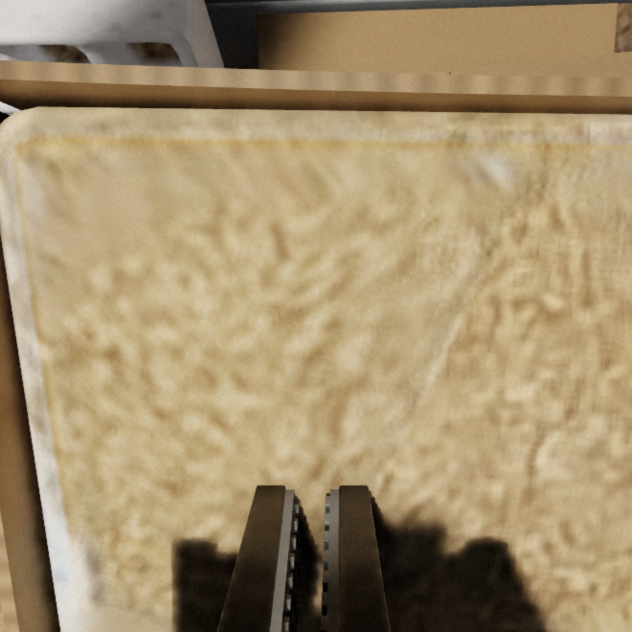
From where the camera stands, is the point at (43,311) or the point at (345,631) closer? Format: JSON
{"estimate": "point at (345,631)"}
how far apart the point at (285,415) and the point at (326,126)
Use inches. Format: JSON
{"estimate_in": 2.3}
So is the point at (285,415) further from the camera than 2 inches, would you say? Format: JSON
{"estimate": true}
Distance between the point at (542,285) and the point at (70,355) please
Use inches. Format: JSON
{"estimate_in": 3.9}
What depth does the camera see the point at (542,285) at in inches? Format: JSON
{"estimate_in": 3.7}
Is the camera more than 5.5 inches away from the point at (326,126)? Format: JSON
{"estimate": false}
